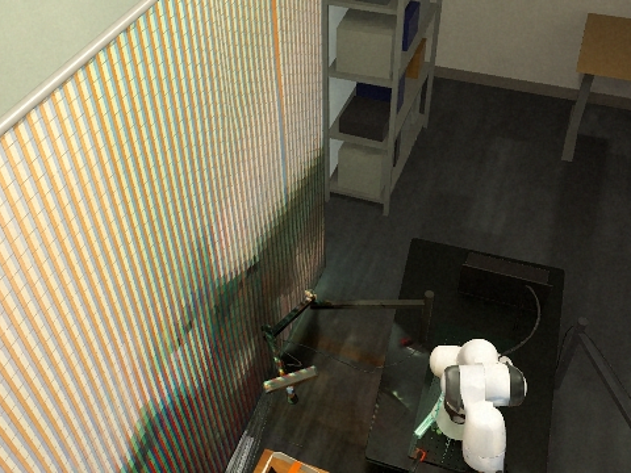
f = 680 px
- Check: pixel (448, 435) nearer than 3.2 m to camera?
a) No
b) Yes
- b) Yes
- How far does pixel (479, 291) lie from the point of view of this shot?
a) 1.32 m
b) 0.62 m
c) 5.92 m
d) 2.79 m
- d) 2.79 m
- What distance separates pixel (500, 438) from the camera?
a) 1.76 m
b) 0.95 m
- a) 1.76 m
